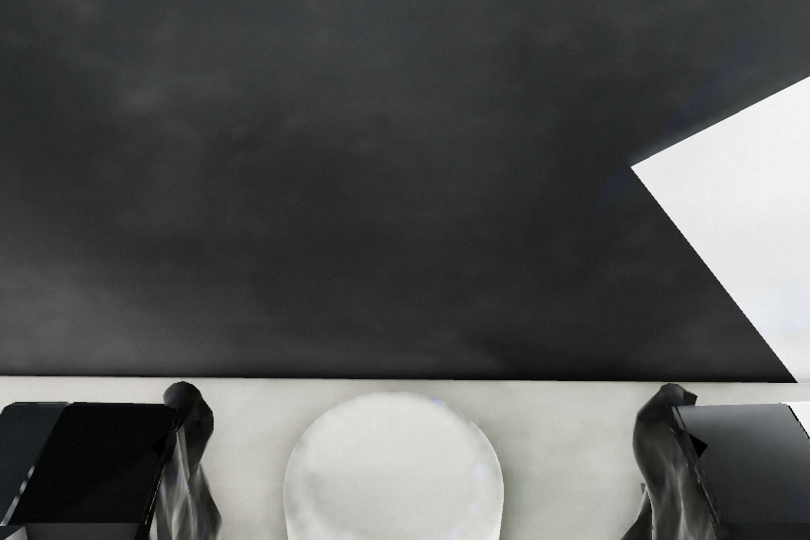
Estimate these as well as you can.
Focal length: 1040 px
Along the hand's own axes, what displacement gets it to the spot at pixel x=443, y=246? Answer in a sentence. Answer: The hand-frame displacement from the fingertips to the spot at pixel x=443, y=246 is 0.2 cm right, 1.3 cm up and 1.7 cm forward.
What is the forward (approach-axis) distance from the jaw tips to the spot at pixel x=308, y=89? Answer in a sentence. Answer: The along-axis distance from the fingertips to the spot at pixel x=308, y=89 works out to 1.1 cm.
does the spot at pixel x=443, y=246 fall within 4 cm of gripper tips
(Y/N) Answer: Y
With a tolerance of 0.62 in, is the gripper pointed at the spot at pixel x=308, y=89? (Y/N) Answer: N
